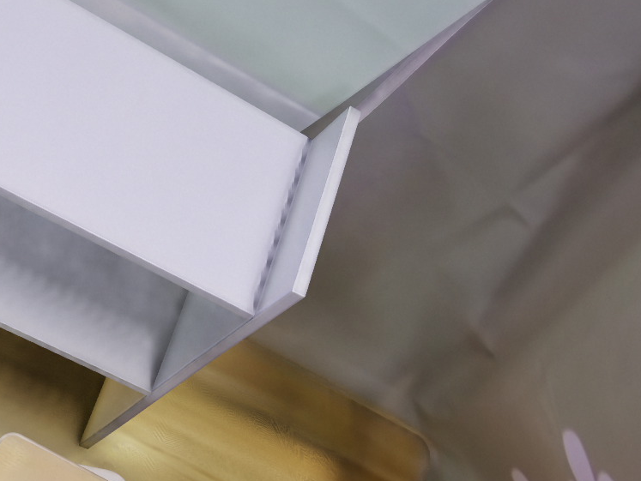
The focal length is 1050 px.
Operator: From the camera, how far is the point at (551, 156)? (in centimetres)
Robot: 76.4 cm
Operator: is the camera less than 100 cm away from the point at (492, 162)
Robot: yes
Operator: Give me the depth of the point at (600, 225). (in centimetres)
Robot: 74.5 cm
